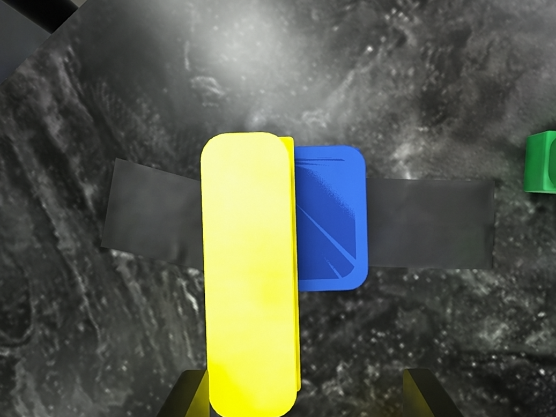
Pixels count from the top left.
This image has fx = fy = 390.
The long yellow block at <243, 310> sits 126 millimetres from the camera.
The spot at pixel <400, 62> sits 217 millimetres from the camera.
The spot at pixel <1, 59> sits 393 millimetres from the camera.
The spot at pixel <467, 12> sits 215 millimetres from the camera.
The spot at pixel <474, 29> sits 215 millimetres from the camera.
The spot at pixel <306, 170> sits 162 millimetres from the camera.
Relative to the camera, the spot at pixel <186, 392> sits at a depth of 86 millimetres.
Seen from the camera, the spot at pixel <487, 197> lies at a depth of 217 millimetres.
